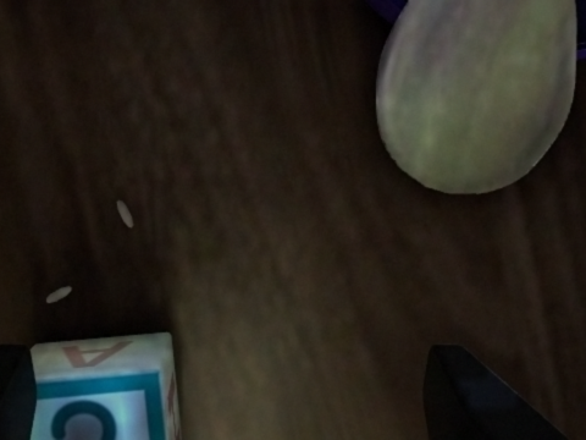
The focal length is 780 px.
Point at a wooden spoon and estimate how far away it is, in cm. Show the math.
Position in the image: (473, 87)
Endpoints: (376, 97), (572, 97)
Size in pixels = 572 - 376 = 196 px
Actual size: about 3.7 cm
Depth = focal length * actual size / size in pixels = 780 * 3.7 / 196 = 14.7 cm
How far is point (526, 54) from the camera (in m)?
0.148
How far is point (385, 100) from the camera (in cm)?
14.6
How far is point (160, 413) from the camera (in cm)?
13.9
